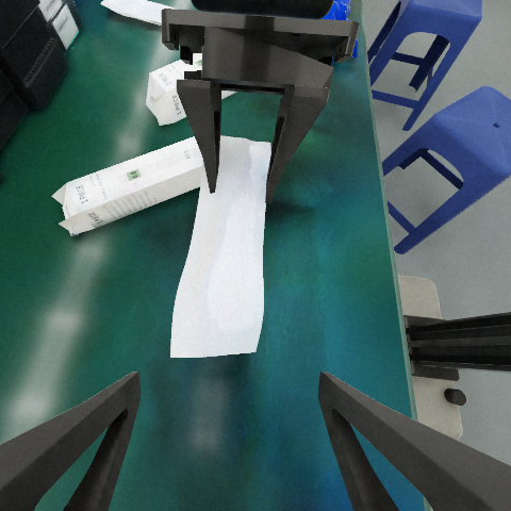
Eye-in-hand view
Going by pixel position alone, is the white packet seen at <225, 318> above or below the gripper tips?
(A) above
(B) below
A
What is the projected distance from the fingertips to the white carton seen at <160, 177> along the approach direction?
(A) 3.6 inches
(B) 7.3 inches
B
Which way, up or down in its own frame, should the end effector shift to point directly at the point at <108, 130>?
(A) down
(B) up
B
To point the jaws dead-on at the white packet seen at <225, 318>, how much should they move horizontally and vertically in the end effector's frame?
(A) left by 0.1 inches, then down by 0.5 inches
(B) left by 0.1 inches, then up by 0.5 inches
B
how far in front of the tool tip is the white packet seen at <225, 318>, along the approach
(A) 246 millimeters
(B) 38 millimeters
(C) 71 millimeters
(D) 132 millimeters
B
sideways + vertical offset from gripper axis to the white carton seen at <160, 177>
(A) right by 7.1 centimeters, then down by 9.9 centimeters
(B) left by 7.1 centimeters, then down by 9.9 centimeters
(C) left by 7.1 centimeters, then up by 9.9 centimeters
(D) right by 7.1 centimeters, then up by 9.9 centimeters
C
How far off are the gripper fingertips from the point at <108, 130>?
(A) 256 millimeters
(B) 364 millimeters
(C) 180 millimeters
B
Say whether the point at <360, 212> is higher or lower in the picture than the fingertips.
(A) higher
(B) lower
A
